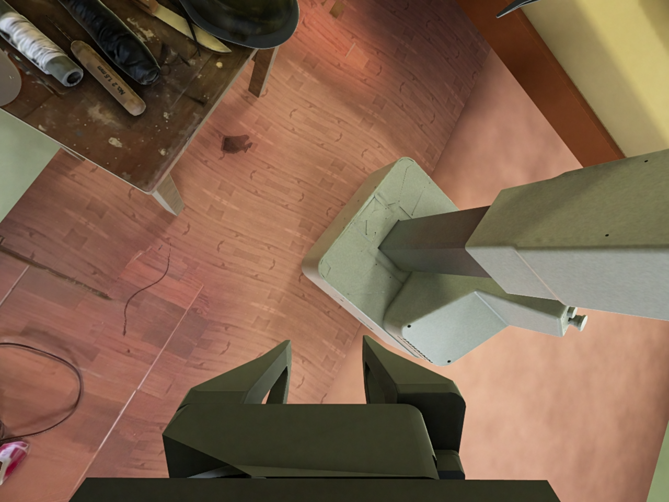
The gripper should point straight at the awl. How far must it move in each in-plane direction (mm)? Left: 262 mm, then up: 191 mm.
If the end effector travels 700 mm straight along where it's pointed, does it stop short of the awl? No.
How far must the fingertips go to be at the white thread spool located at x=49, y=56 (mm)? 428 mm.
